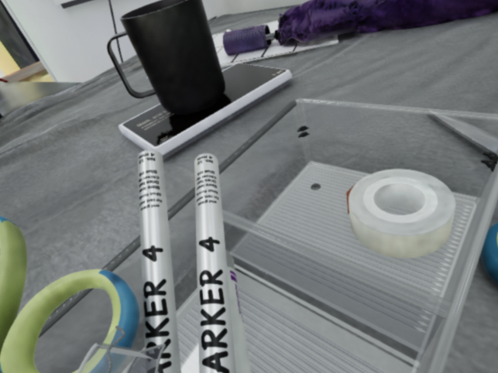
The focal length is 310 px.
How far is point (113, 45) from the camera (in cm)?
123.3
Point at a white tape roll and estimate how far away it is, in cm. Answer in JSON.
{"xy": [400, 192], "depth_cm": 18.5}
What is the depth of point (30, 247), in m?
0.265
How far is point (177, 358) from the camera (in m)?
0.120
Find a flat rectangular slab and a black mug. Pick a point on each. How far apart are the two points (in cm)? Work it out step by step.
Flat rectangular slab: at (173, 138), depth ≈ 31.4 cm
Black mug: at (180, 80), depth ≈ 31.6 cm
Offset across the image ≈ 6.0 cm
Depth offset = 31.6 - 31.4 = 0.2 cm
Straight-line distance = √(offset across the image² + depth offset²) = √(6.0² + 0.2²) = 6.0 cm
